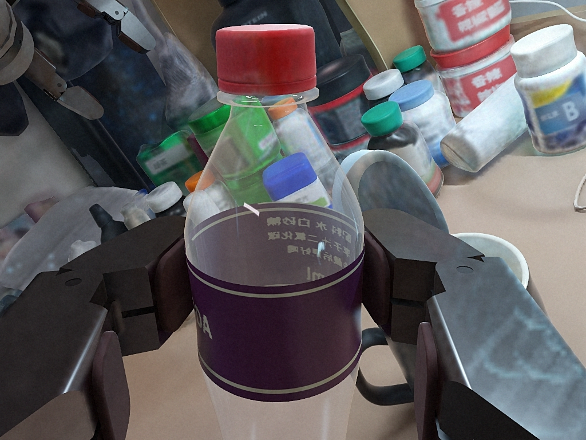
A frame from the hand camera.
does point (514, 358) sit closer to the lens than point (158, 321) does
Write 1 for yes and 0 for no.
1
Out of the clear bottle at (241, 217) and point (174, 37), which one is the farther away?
Point (174, 37).
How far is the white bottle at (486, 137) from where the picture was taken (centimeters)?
51.2 cm.
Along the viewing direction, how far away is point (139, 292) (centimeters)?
16.4 cm.
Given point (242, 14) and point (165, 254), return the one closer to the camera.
Point (165, 254).
